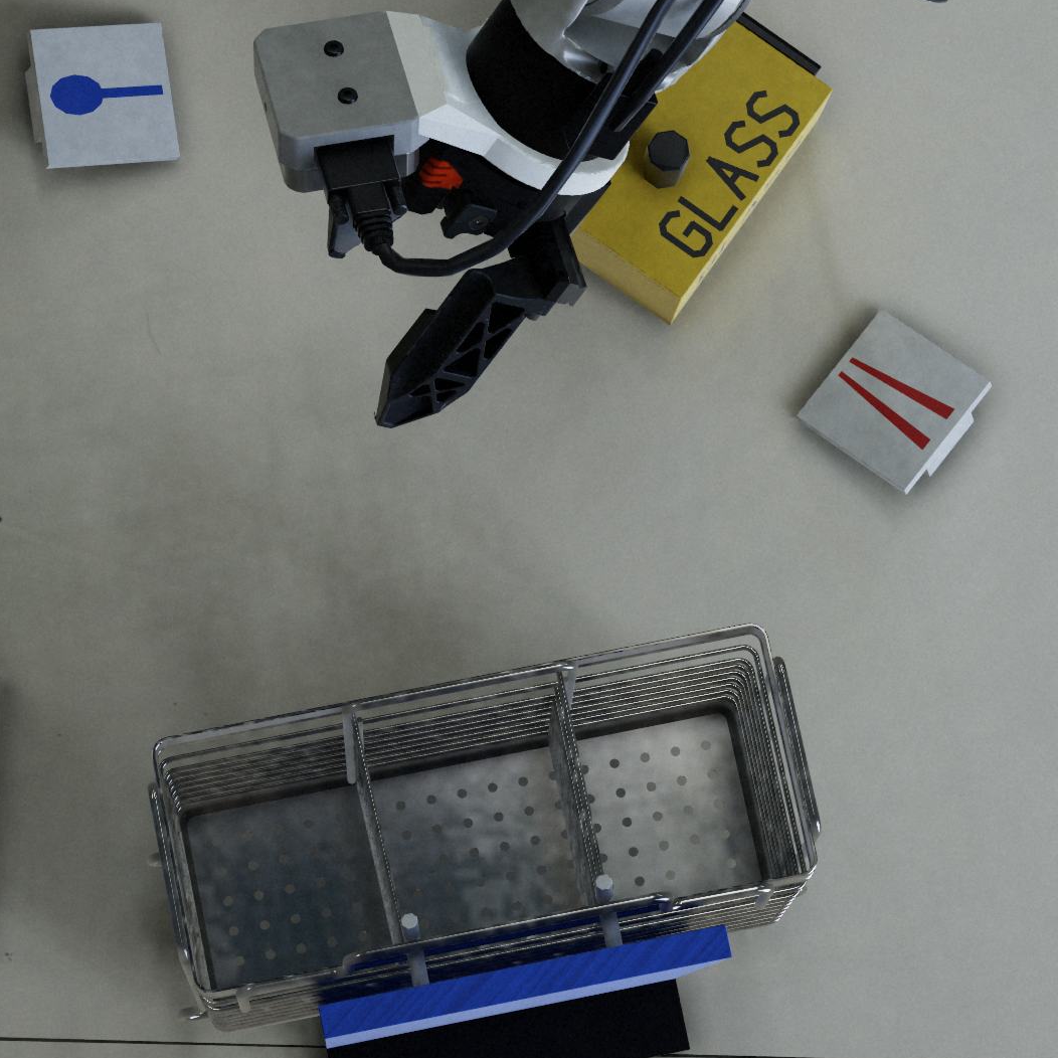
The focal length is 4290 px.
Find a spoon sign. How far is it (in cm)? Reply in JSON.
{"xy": [102, 83], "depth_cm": 153.5}
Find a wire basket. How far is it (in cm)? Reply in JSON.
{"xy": [288, 925], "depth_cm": 146.3}
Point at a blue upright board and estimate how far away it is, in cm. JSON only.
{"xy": [555, 1002], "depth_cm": 148.1}
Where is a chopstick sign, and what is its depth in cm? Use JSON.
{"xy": [887, 387], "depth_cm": 152.5}
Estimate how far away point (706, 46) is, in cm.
129.0
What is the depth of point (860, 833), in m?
1.514
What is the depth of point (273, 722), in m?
1.357
